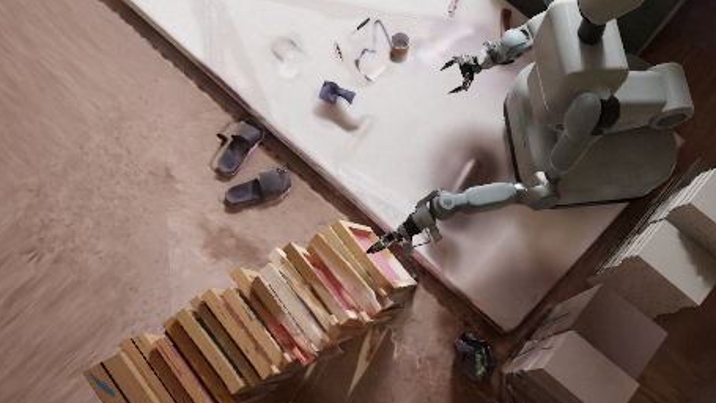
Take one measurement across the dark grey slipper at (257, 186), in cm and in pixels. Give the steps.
True size: about 27.5 cm
Endpoints: (225, 193), (291, 179)
Apparent size = sqrt((291 - 225)^2 + (193 - 179)^2) = 67 px
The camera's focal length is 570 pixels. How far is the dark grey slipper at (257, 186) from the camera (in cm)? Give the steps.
Depth = focal length * true size / apparent size = 570 * 27.5 / 67 = 234.0 cm
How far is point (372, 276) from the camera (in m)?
1.912
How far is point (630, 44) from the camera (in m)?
2.343
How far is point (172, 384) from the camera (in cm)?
174.3
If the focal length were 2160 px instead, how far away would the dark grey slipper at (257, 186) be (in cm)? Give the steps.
Depth = focal length * true size / apparent size = 2160 * 27.5 / 67 = 886.6 cm
